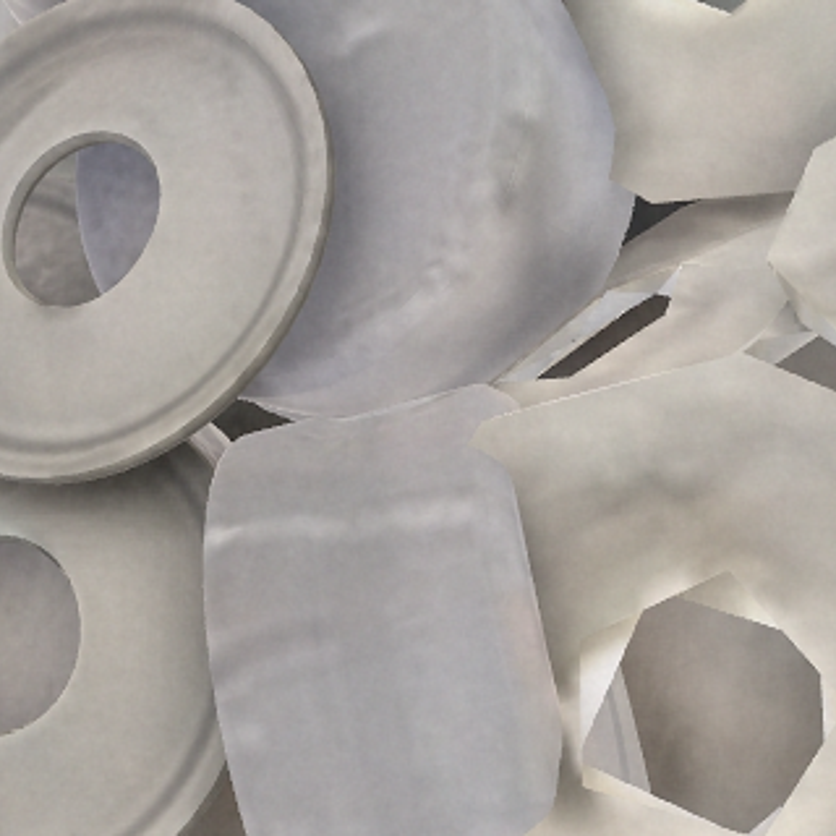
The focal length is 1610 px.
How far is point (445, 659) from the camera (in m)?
0.120
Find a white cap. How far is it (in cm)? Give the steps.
Position in the image: (380, 583)
Edges: (209, 649), (537, 604)
Span in the image = √((537 - 209)² + (649 - 604)²) = 331 px
Real span ≈ 2.6 cm
Depth = focal length × real span / span in the image = 1610 × 2.6 / 331 = 12.6 cm
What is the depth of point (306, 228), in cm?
15.1
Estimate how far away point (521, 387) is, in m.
0.150
